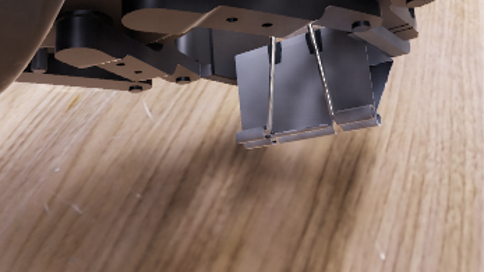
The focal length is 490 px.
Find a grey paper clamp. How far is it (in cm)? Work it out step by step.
Position in the image: (286, 78)
Opposite edges: (238, 94), (391, 68)
Size in the image = √((391 − 238)² + (94 − 68)²) = 155 px
Real size ≈ 5.4 cm
Distance from the camera = focal length × real size / size in the image = 490 × 5.4 / 155 = 17.1 cm
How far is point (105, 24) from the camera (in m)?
0.110
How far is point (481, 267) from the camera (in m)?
0.156
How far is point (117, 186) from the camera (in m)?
0.210
